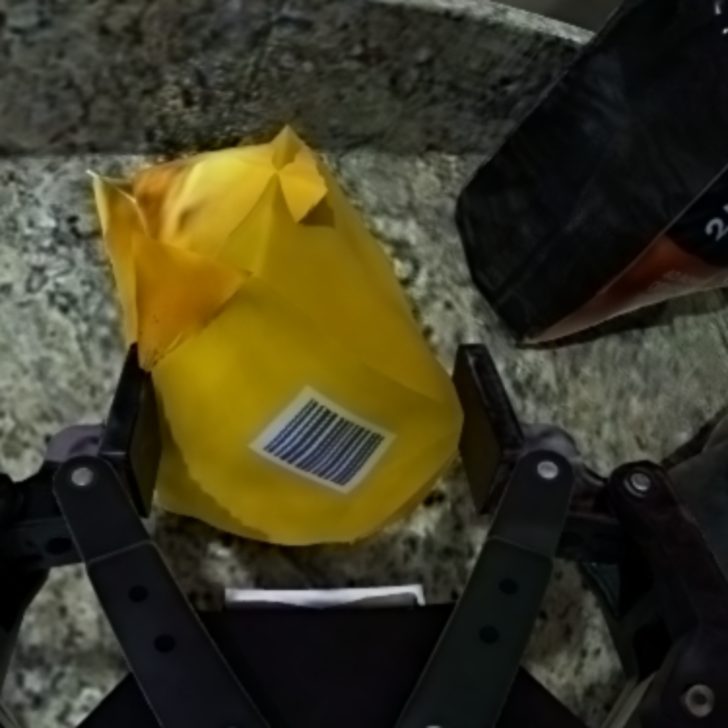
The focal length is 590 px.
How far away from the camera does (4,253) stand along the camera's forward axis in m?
0.206

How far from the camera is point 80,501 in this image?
0.092m

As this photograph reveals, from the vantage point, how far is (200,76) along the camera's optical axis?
0.224 metres

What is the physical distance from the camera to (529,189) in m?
0.280

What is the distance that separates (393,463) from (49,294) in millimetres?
157

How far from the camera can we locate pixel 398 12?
0.230 m

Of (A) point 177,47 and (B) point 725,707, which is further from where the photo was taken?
(A) point 177,47

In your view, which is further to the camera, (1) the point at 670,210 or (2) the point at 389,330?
(1) the point at 670,210

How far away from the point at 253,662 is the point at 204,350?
0.203 ft

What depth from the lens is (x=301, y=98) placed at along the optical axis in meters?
0.262

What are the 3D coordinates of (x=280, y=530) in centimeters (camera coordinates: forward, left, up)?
(14.7, 2.0, -4.3)

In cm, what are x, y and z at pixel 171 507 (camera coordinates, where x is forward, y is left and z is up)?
(15.7, 5.2, -4.2)

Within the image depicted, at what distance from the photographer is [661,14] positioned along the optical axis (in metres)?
0.206

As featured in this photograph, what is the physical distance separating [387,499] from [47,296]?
0.514 ft

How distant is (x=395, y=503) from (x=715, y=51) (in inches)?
9.07

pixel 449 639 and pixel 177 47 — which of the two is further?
pixel 177 47

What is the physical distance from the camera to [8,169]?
220 millimetres
